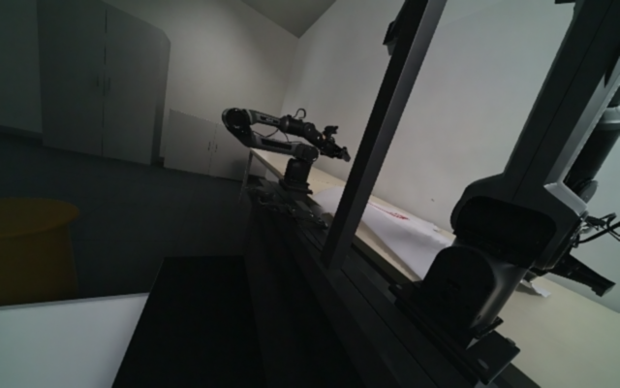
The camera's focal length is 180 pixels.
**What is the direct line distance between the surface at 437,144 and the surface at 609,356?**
I get 36.0 in.

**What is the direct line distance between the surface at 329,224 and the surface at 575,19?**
I get 23.3 in.

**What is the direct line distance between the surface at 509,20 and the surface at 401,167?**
I get 30.5 in.

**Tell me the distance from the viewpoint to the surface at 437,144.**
Around 39.6 in.

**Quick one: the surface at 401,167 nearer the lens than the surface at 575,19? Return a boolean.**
False

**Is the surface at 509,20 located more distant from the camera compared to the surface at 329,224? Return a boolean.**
True

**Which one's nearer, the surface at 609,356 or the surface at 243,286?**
Going with the surface at 609,356.

